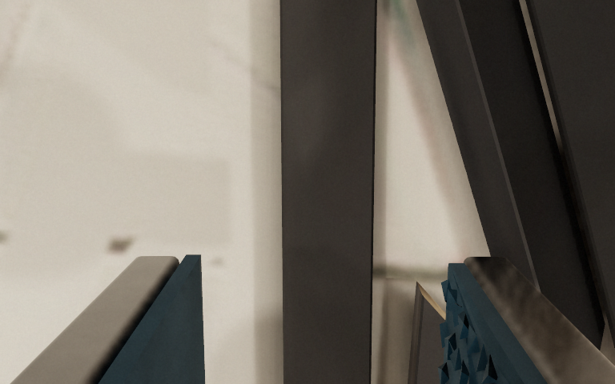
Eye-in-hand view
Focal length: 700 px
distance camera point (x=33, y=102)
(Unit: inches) about 6.1 inches
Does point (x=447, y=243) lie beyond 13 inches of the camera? no
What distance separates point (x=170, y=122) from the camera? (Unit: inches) about 6.1 inches
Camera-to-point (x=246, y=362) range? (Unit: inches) about 6.5 inches
